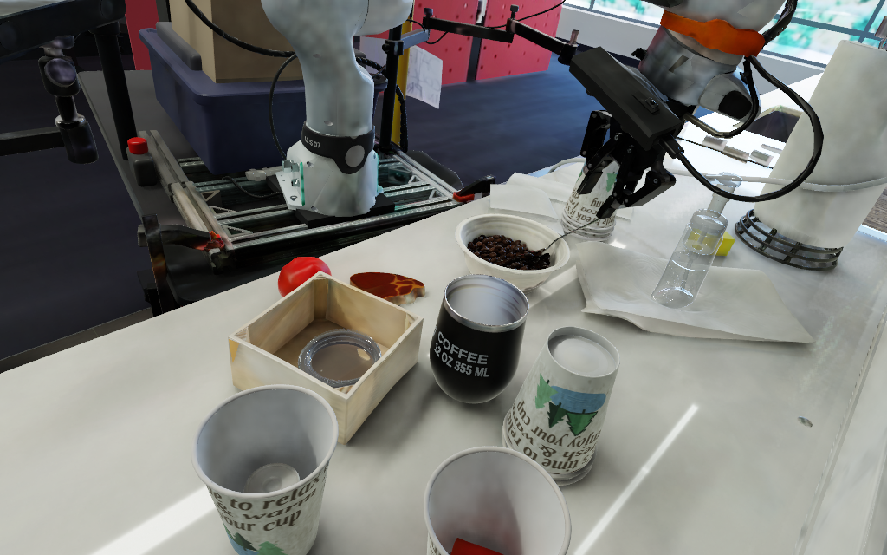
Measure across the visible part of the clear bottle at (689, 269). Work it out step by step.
Actual size ≈ 5.2 cm
Endpoints: (669, 259), (705, 277)
Size in pixels = √((705 - 669)² + (277 - 259)²) = 40 px
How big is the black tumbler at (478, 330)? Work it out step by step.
Actual size ≈ 12.5 cm
Endpoints: (464, 402), (490, 275)
Size in pixels = √((490 - 464)² + (402 - 275)²) = 130 px
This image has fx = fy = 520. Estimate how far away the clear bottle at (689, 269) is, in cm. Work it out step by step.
Distance from the camera = focal length × actual size / size in pixels = 520 × 5.2 / 40 = 67.6 cm
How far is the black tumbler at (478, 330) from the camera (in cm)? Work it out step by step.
Distance from the camera = focal length × actual size / size in pixels = 520 × 12.5 / 130 = 50.0 cm
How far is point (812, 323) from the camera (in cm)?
73.4
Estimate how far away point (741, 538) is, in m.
0.442
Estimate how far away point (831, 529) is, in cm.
40.8
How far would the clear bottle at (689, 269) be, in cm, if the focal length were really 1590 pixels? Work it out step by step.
Distance from the camera = focal length × actual size / size in pixels = 1590 × 5.2 / 40 = 206.7 cm
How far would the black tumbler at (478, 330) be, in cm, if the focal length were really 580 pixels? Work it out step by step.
Distance from the camera = focal length × actual size / size in pixels = 580 × 12.5 / 130 = 55.8 cm
